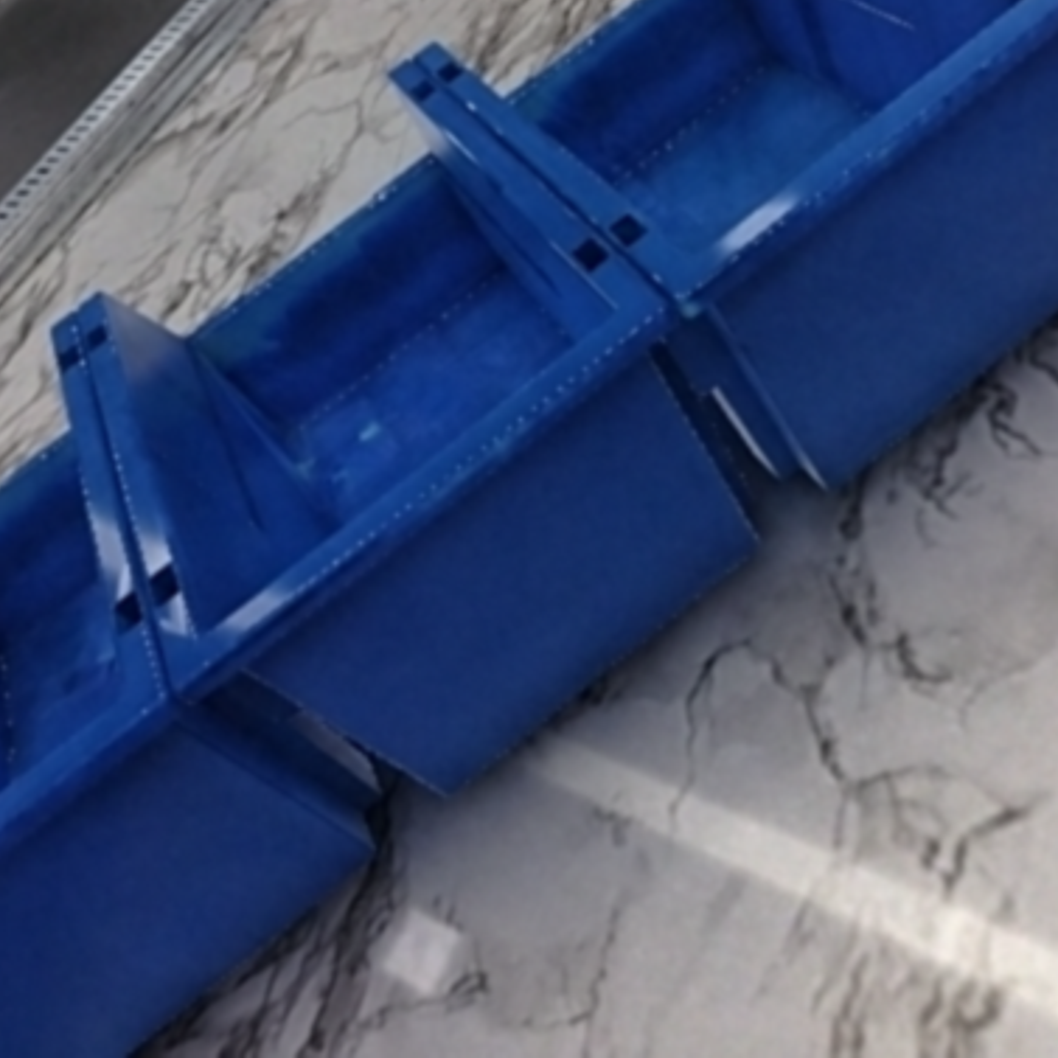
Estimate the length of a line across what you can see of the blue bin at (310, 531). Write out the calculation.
Physical size ≈ 15.1 cm
Edges: (160, 634), (625, 261)
Size in the image = √((625 - 160)² + (634 - 261)²) = 596 px
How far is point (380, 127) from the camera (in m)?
0.659
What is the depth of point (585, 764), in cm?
35.4
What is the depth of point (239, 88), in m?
0.776
